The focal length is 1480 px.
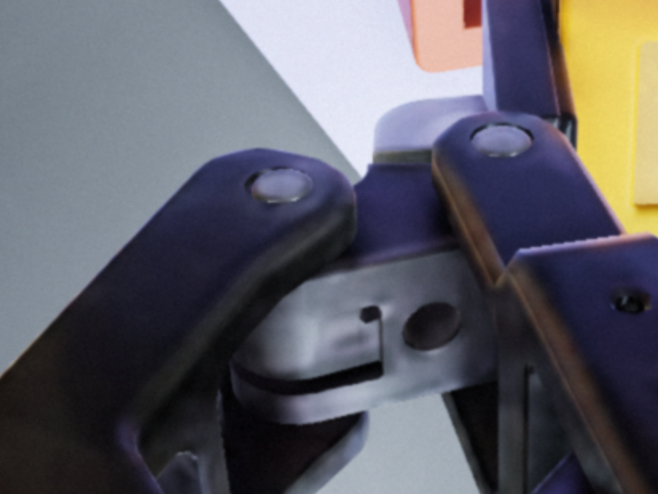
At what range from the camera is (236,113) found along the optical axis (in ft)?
0.93

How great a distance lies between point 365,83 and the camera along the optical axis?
280 millimetres

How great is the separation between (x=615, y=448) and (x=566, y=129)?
0.167 ft

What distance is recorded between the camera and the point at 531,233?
11.1cm

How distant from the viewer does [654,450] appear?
0.08 metres

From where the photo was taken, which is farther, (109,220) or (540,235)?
(109,220)

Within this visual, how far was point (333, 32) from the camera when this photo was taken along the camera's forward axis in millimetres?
271

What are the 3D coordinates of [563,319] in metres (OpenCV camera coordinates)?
(0.015, 0.005, 0.094)

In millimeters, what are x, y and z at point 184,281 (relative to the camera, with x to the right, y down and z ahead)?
(-11, 2, 108)

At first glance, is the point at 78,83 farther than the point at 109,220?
No

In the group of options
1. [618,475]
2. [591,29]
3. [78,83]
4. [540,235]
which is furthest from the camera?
[78,83]

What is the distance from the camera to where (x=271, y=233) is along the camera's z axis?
113 millimetres

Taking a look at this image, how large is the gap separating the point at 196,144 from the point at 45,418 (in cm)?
19.4

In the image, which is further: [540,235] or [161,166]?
[161,166]

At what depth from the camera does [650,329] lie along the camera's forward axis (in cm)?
9.3

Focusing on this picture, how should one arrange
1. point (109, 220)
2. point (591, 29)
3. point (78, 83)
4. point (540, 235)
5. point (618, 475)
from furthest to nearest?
point (109, 220) → point (78, 83) → point (591, 29) → point (540, 235) → point (618, 475)

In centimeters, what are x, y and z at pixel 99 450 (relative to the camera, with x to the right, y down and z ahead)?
(-1.4, 1.3, 9.3)

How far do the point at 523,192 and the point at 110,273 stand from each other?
32mm

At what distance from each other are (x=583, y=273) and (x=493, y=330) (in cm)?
2.8

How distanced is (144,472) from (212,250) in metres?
0.02

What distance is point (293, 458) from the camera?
0.12 m

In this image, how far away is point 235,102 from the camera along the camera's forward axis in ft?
0.93

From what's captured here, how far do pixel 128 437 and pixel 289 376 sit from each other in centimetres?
2.9
